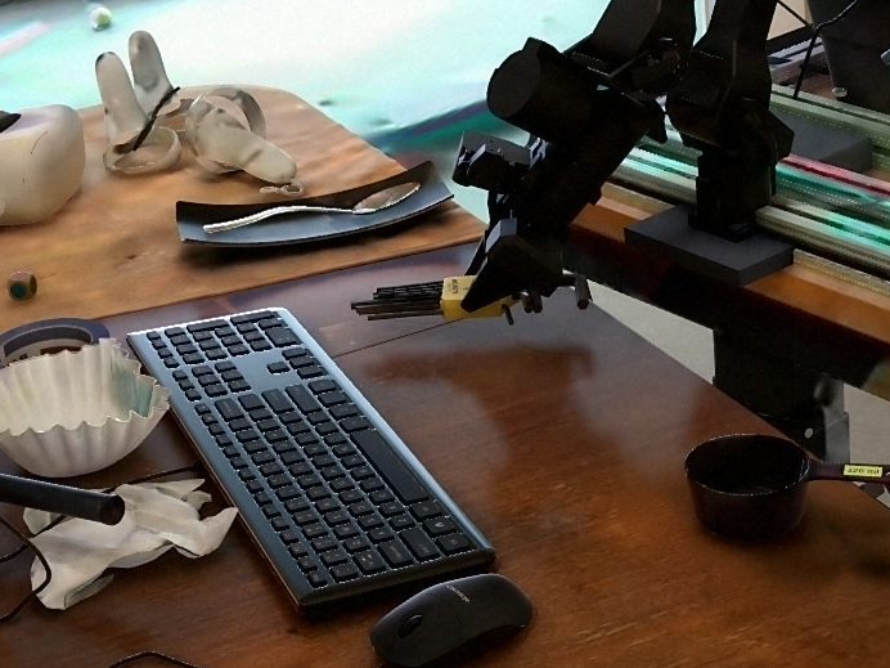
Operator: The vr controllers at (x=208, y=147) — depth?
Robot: Approximately 1.84 m
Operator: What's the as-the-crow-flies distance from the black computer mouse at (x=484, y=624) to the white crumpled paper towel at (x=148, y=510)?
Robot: Approximately 0.29 m
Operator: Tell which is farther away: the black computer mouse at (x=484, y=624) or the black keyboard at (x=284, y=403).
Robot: The black keyboard
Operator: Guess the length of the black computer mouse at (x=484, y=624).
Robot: Approximately 0.10 m
